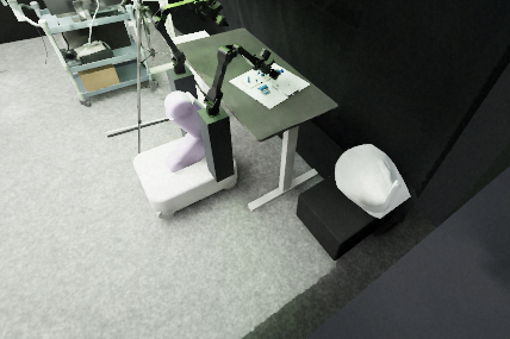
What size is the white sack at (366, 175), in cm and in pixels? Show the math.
Real size ~ 47.3 cm
Edge pixels: (344, 153), (396, 205)
Apparent size = sqrt((396 - 344)**2 + (205 - 153)**2) = 74 px
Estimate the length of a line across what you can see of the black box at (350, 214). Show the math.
Real size ~ 49.0 cm
Edge pixels: (323, 180), (367, 236)
Apparent size = sqrt((367 - 323)**2 + (236 - 180)**2) = 71 px
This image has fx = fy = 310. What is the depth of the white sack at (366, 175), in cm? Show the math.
Depth = focal length * real size / apparent size = 310 * 47.3 / 74 = 198.1 cm
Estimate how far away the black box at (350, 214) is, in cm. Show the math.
Depth = focal length * real size / apparent size = 310 * 49.0 / 71 = 213.9 cm
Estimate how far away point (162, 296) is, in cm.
183.8
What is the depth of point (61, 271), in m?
1.90
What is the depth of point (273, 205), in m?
2.33
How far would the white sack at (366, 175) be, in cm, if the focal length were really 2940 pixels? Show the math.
Depth = focal length * real size / apparent size = 2940 * 47.3 / 74 = 1879.2 cm
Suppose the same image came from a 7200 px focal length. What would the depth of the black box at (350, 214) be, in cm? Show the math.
Depth = focal length * real size / apparent size = 7200 * 49.0 / 71 = 4969.0 cm
